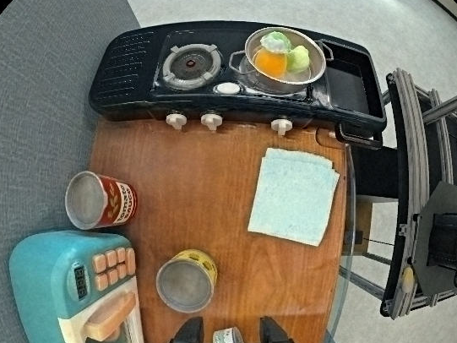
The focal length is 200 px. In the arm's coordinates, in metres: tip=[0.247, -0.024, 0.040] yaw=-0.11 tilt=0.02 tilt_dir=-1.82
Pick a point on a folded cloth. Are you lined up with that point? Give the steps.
Folded cloth: pixel (309, 179)
Going straight down, the gripper lands at: (232, 289)
Offset right in the picture ≈ 0.104 m
Offset up in the picture ≈ 0.149 m
Picture right, in the arm's axes = (cos(yaw), sin(yaw)) = (cos(-0.11), sin(-0.11)) = (0.994, -0.110)
Picture up, in the arm's axes = (-sin(yaw), cos(yaw)) = (0.110, 0.994)
Move = offset right * picture right + offset up * picture up = 0.104 * (0.994, -0.110) + 0.149 * (0.110, 0.994) = (0.120, 0.137) m
Target = tip + move = (0.247, -0.024) + (0.120, 0.137) = (0.367, 0.113) m
Distance to move = sqrt(0.120^2 + 0.137^2) = 0.182 m
Lined up (within 0.02 m)? 0.182 >= 0.02, so no
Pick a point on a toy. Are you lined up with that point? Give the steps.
Toy: pixel (265, 61)
Going straight down, the gripper lands at: (232, 289)
Offset right in the picture ≈ 0.038 m
Offset up in the picture ≈ 0.275 m
Picture right, in the arm's axes = (cos(yaw), sin(yaw)) = (cos(-0.11), sin(-0.11)) = (0.994, -0.110)
Picture up, in the arm's axes = (-sin(yaw), cos(yaw)) = (0.110, 0.994)
Move = offset right * picture right + offset up * picture up = 0.038 * (0.994, -0.110) + 0.275 * (0.110, 0.994) = (0.068, 0.269) m
Target = tip + move = (0.247, -0.024) + (0.068, 0.269) = (0.315, 0.245) m
Distance to move = sqrt(0.068^2 + 0.269^2) = 0.277 m
Lined up (within 0.02 m)? 0.277 >= 0.02, so no
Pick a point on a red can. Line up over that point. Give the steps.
Red can: pixel (103, 210)
Going straight down, the gripper lands at: (232, 289)
Offset right in the picture ≈ -0.136 m
Offset up in the picture ≈ 0.108 m
Picture right, in the arm's axes = (cos(yaw), sin(yaw)) = (cos(-0.11), sin(-0.11)) = (0.994, -0.110)
Picture up, in the arm's axes = (-sin(yaw), cos(yaw)) = (0.110, 0.994)
Move = offset right * picture right + offset up * picture up = -0.136 * (0.994, -0.110) + 0.108 * (0.110, 0.994) = (-0.123, 0.122) m
Target = tip + move = (0.247, -0.024) + (-0.123, 0.122) = (0.124, 0.098) m
Distance to move = sqrt((-0.123)^2 + 0.122^2) = 0.173 m
Lined up to begin with (within 0.02 m)? 0.173 >= 0.02, so no
